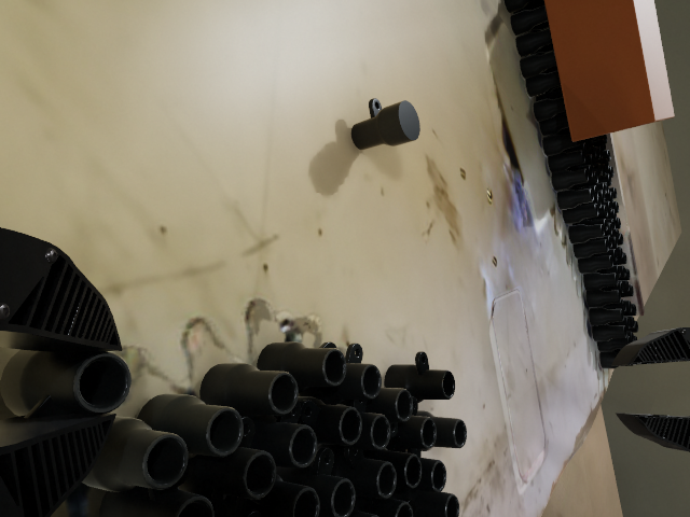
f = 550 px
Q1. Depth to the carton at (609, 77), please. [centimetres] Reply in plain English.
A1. 62.7 cm or so.

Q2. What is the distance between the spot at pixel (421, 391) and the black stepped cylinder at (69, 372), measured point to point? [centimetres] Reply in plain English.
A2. Just about 23.8 cm.

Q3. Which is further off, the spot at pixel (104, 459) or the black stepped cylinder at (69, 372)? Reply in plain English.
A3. That's the spot at pixel (104, 459).

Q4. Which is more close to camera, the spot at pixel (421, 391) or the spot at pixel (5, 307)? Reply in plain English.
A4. Should be the spot at pixel (5, 307).

